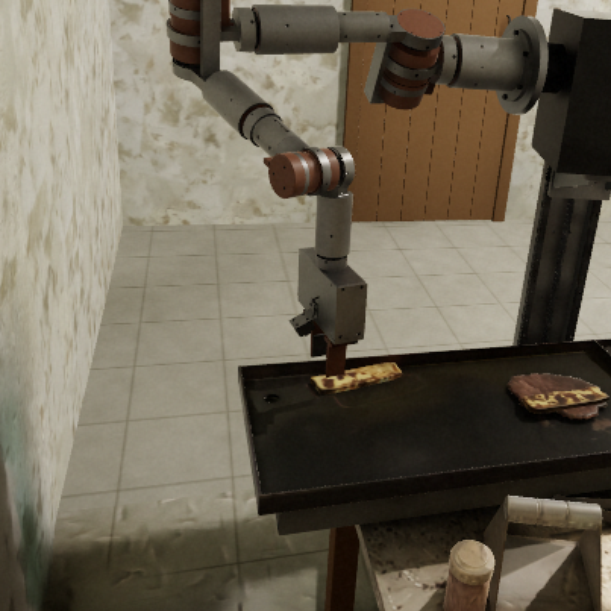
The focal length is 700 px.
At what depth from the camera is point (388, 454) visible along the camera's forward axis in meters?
0.916

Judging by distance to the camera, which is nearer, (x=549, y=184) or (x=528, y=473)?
(x=528, y=473)

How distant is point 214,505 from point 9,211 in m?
0.934

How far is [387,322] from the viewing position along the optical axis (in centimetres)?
282.5

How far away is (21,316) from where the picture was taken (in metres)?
1.562

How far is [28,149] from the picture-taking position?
1.610 metres

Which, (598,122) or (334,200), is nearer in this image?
(334,200)

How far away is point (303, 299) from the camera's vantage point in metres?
1.034

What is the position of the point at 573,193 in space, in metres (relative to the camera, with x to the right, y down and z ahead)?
(0.588, -0.244, 1.462)

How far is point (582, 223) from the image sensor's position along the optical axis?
156.6 cm

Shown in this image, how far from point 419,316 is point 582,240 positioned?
132.7 centimetres

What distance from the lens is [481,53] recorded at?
1.130 metres

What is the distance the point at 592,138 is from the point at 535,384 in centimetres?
46.7

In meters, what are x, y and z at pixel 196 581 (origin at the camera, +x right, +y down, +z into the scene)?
(-0.240, 0.628, 1.761)

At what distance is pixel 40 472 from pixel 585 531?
1265mm

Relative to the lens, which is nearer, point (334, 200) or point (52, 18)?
point (334, 200)

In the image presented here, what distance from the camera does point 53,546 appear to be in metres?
1.857
